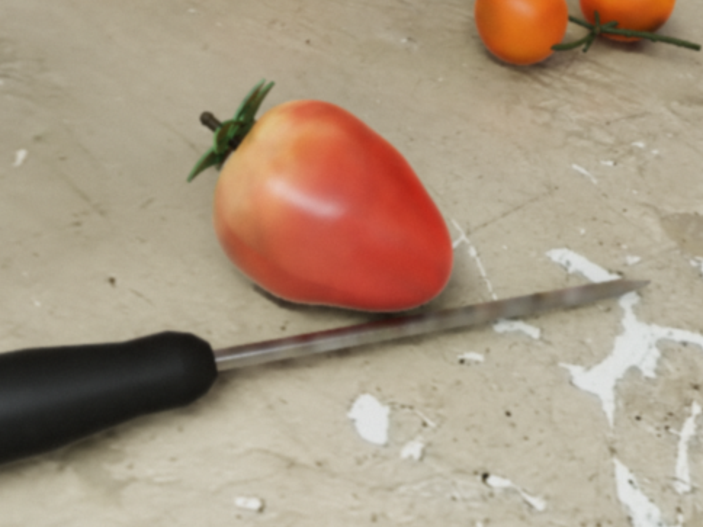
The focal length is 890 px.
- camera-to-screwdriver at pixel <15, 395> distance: 9 in
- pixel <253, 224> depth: 10 in
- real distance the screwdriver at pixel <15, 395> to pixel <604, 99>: 10 in
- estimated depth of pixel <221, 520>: 9 in
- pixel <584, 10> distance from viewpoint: 16 in
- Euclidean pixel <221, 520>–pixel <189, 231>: 4 in
